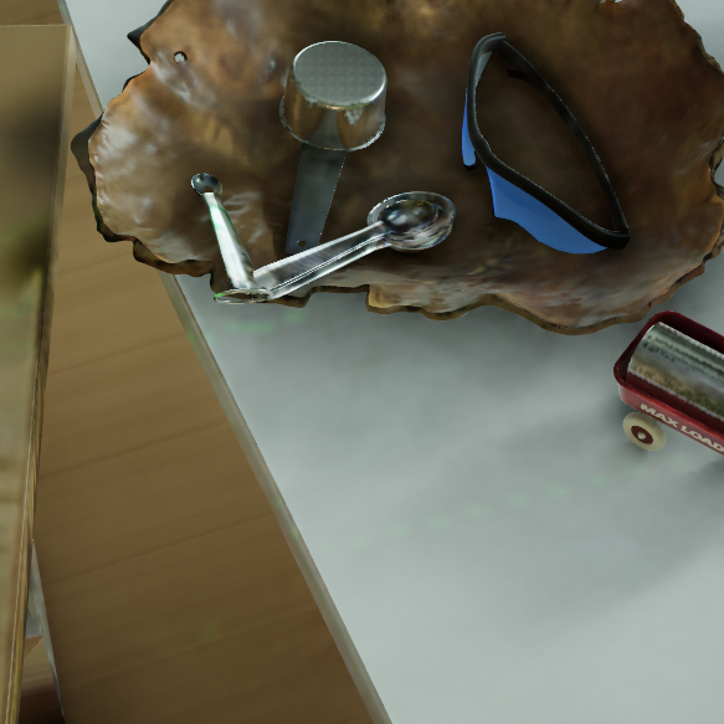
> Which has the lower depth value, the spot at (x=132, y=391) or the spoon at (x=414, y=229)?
the spoon at (x=414, y=229)
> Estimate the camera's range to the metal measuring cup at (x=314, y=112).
1.26 m
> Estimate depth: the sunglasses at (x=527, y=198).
1.24 m
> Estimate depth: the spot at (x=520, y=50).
1.31 m
